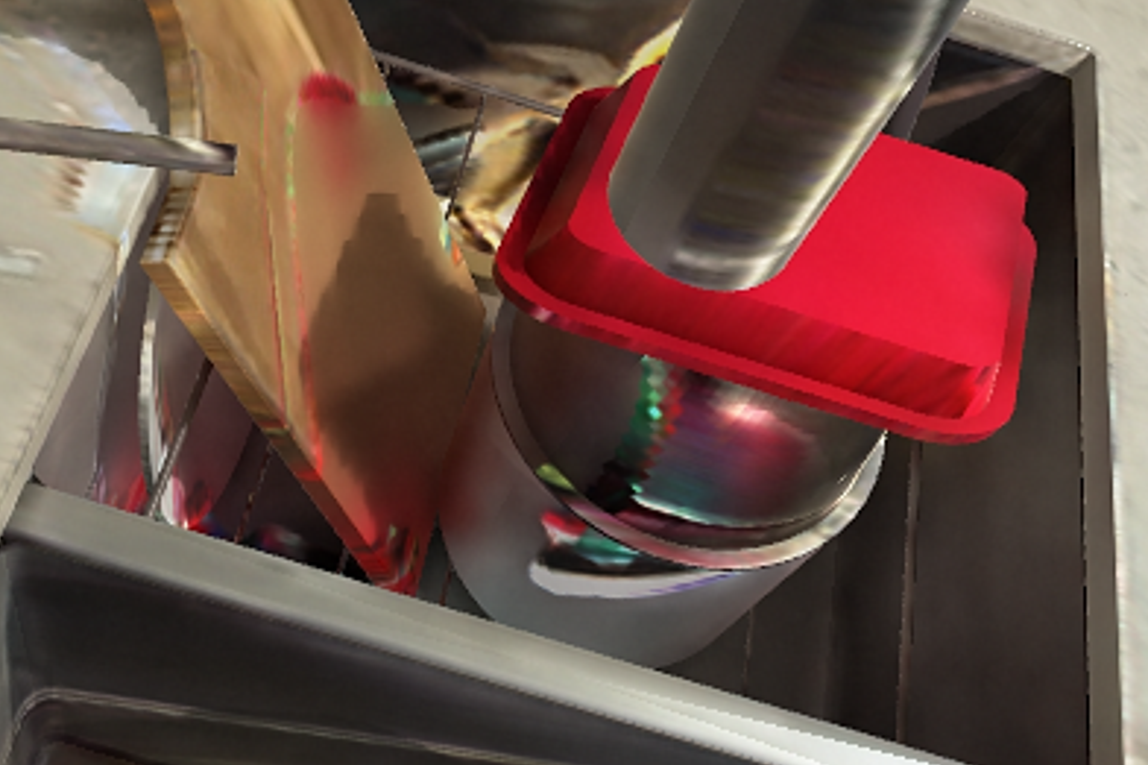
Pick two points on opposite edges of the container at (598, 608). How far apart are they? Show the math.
True span ≈ 16.3 cm
Edge pixels: (448, 448), (723, 629)
Span in pixels = sqrt((723 - 448)^2 + (629 - 448)^2) = 329 px
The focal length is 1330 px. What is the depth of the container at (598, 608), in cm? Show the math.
Depth = focal length * true span / span in pixels = 1330 * 16.3 / 329 = 65.9 cm
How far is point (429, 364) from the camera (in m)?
0.72
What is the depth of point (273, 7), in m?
0.56
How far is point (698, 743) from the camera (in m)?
0.45
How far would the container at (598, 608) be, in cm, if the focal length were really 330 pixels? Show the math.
Depth = focal length * true span / span in pixels = 330 * 16.3 / 329 = 16.3 cm
